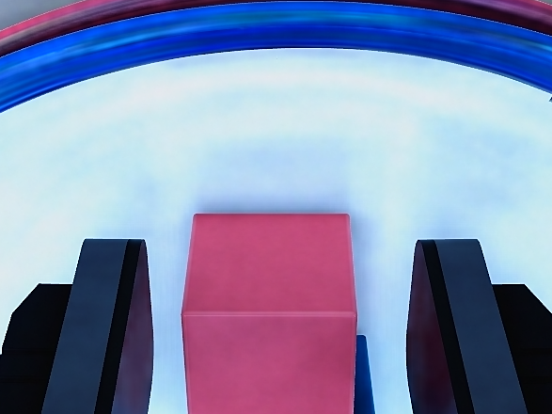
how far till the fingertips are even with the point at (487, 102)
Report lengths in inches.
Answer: 0.2 inches
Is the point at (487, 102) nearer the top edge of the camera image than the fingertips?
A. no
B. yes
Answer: B
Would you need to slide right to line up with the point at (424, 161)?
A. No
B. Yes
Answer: B
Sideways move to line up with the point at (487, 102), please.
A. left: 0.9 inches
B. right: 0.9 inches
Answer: B
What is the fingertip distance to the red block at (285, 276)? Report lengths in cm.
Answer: 0.7 centimeters
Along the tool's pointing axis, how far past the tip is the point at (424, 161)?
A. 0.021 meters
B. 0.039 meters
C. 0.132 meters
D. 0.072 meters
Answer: A
